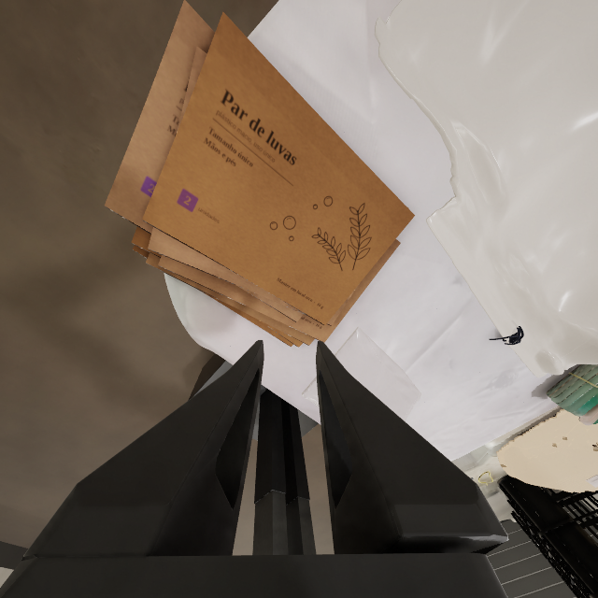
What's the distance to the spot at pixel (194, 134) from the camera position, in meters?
Looks like 0.122 m.

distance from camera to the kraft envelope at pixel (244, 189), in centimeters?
Approximately 13.8 cm.

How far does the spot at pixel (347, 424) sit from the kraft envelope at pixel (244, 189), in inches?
It's about 6.0 in.

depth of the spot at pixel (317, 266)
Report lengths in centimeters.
The camera is 16.8 cm from the spot at pixel (317, 266).

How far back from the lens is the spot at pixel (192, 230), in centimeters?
It's roughly 14.4 cm from the lens.

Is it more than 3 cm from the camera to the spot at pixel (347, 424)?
yep

